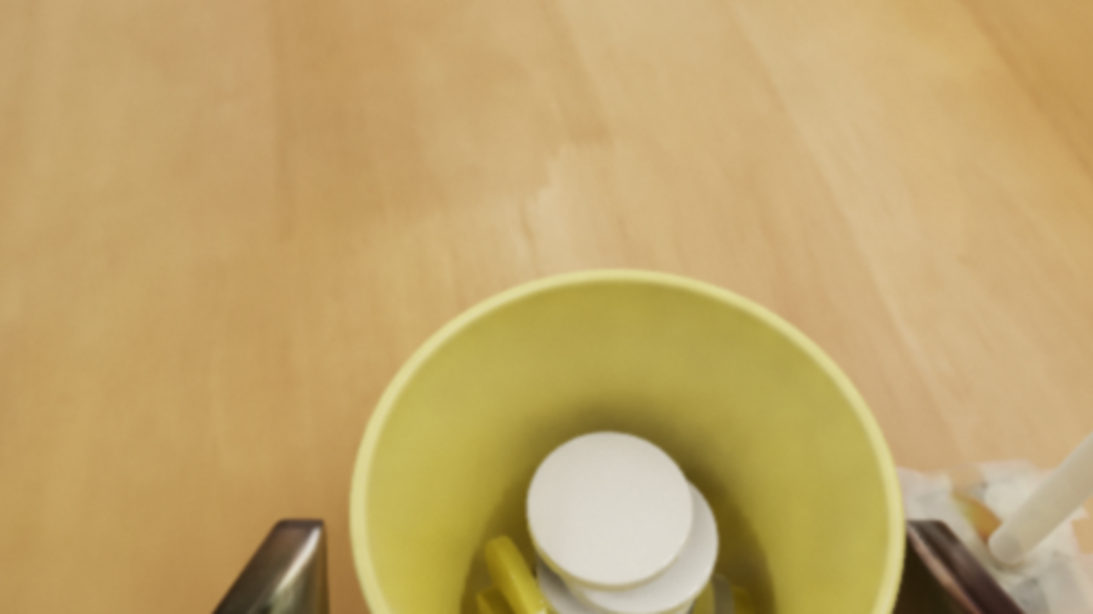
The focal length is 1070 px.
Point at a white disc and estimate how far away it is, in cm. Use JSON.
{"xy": [639, 530], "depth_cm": 18.0}
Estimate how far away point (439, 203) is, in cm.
29.9
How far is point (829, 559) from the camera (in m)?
0.17
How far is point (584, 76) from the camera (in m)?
0.34
